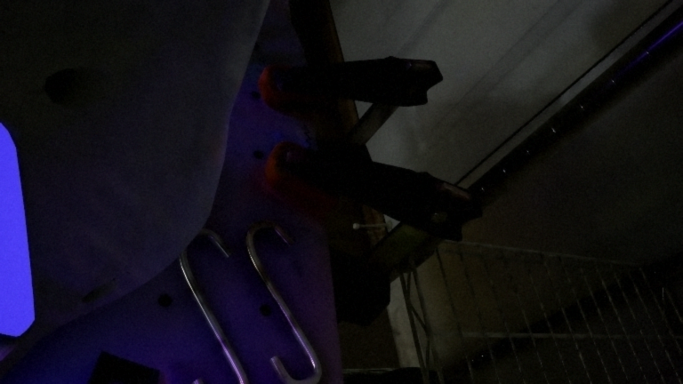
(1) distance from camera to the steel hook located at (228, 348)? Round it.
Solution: 8 in
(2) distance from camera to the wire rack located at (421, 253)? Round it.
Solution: 20 in
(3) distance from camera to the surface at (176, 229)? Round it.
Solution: 6 in
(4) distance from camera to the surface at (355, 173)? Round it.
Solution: 10 in
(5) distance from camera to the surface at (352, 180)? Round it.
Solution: 10 in
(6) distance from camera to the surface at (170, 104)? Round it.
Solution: 4 in
